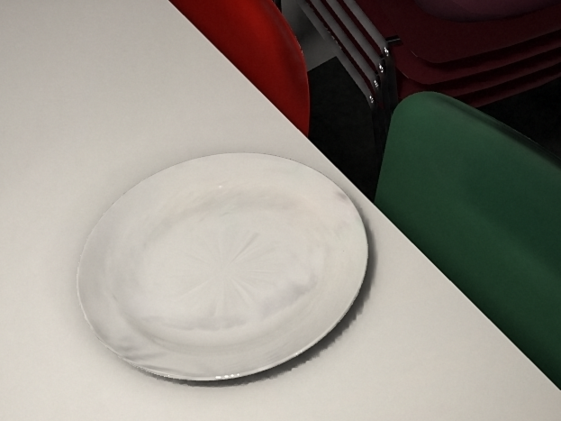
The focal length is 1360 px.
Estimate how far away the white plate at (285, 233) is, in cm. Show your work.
Actual size ~ 26.0 cm
Edge pixels: (83, 312), (361, 219)
Size in pixels = sqrt((361 - 83)**2 + (312 - 219)**2) = 293 px
Distance = focal length * actual size / size in pixels = 1360 * 26.0 / 293 = 120.7 cm
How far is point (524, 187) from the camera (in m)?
1.26
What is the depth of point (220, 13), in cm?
154.2
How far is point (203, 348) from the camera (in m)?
1.16
